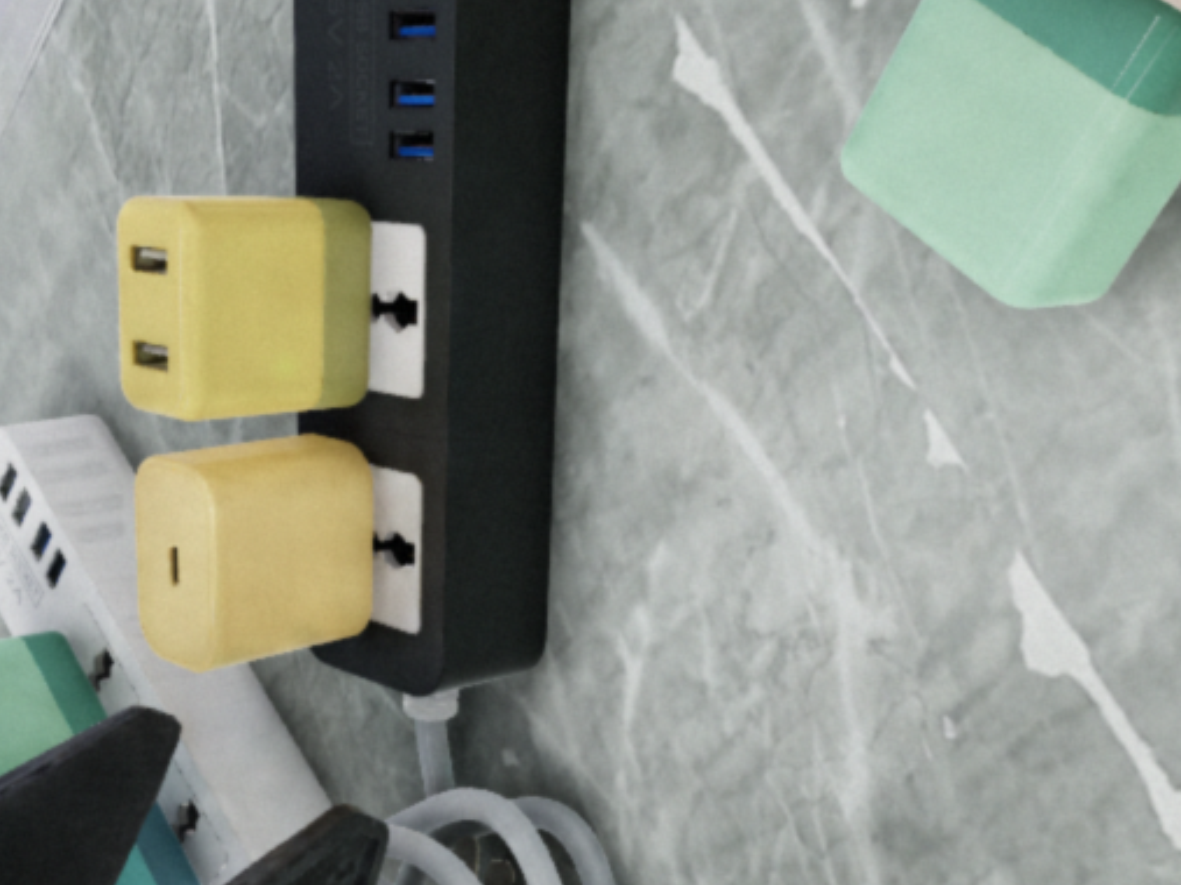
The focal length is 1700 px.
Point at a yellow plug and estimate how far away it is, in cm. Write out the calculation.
Pixel: (262, 341)
Edge pixels: (118, 308), (369, 308)
Span in the image = 369 - 118 = 251 px
Real span ≈ 5.0 cm
Depth = focal length * real span / span in the image = 1700 * 5.0 / 251 = 33.9 cm
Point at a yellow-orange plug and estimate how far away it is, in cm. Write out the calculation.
Pixel: (292, 553)
Edge pixels: (137, 569), (372, 536)
Span in the image = sqrt((372 - 137)^2 + (569 - 536)^2) = 237 px
Real span ≈ 4.9 cm
Depth = focal length * real span / span in the image = 1700 * 4.9 / 237 = 35.1 cm
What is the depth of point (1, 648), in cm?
44.9
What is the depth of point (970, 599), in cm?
29.4
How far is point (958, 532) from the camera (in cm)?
29.3
